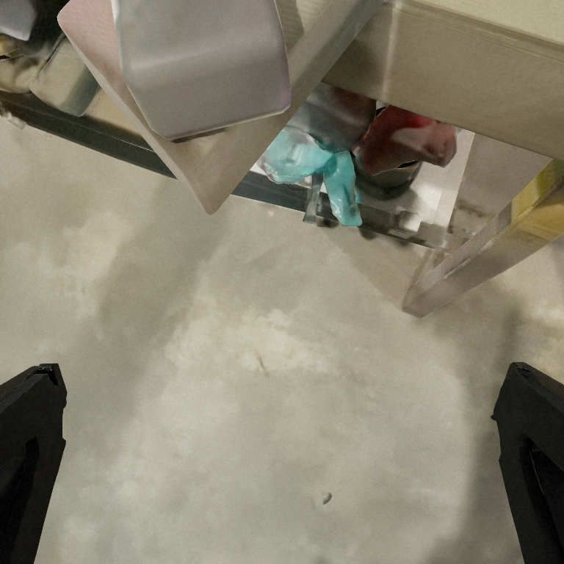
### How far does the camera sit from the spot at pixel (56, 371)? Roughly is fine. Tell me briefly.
The z-distance from the camera to the spot at pixel (56, 371) is 10 centimeters.

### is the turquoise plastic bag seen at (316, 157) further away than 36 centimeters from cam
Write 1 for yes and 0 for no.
1

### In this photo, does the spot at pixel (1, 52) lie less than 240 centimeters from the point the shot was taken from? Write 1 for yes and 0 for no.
1

